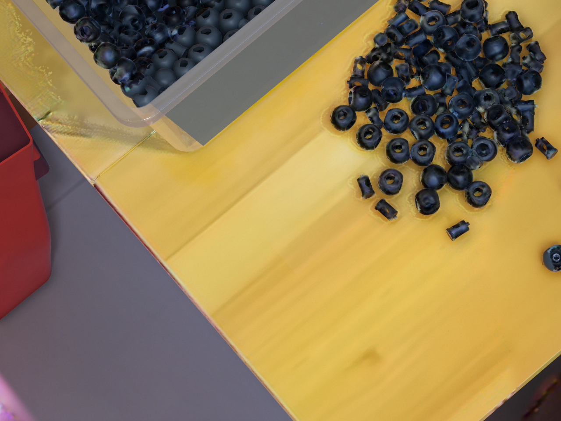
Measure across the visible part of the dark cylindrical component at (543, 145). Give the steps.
Actual size ≈ 1.6 cm
Opposite edges: (536, 138), (554, 156)
Apparent size = √((554 − 536)² + (156 − 138)²) = 25 px
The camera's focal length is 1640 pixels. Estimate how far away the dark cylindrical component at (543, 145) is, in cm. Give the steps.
Distance = focal length × actual size ÷ apparent size = 1640 × 1.6 ÷ 25 = 105.0 cm
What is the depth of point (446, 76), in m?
1.10
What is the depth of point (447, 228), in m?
1.07
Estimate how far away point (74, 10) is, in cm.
109.5
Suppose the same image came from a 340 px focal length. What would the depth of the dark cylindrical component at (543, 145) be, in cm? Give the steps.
Distance = focal length × actual size ÷ apparent size = 340 × 1.6 ÷ 25 = 21.8 cm
